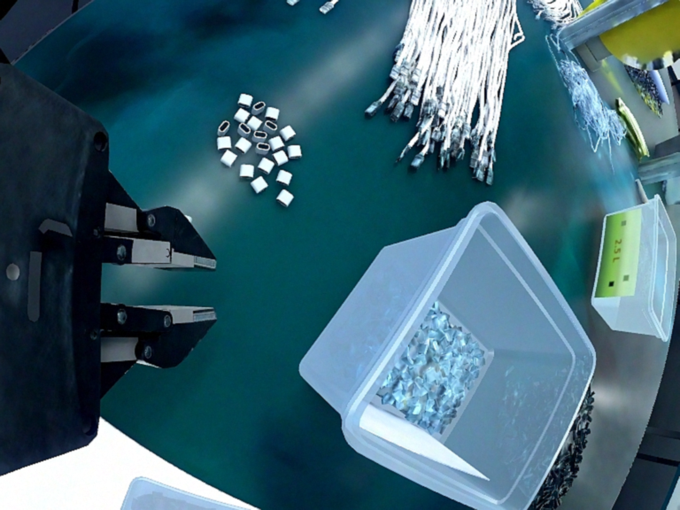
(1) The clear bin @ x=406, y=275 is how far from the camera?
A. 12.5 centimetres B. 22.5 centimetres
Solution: B
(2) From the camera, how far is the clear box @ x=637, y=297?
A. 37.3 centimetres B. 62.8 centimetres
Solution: A
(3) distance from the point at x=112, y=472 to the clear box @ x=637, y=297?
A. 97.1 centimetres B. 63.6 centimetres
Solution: B
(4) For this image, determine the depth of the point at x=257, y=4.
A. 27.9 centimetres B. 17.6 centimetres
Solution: A
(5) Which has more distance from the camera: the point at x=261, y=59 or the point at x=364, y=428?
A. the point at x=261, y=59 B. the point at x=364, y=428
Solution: A
